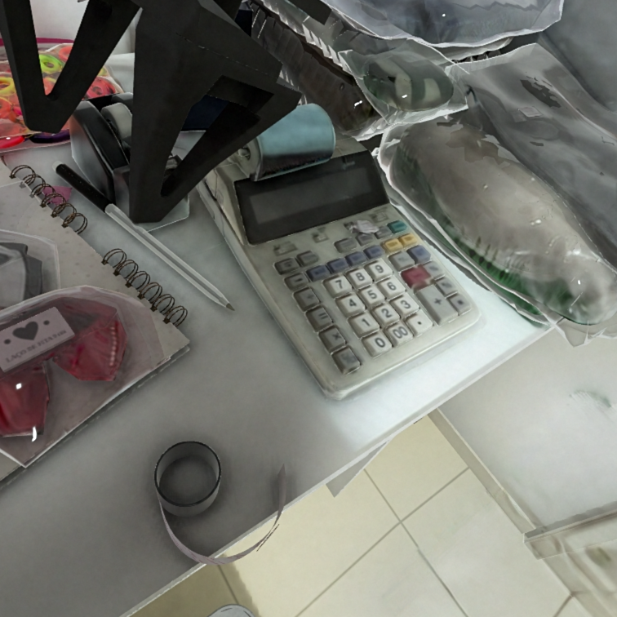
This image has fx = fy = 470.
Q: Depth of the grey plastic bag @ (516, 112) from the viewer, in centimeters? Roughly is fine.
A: About 35 centimeters
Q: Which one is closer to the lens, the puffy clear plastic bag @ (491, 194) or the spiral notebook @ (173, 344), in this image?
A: The spiral notebook
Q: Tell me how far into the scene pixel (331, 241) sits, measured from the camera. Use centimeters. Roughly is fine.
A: About 34 centimeters
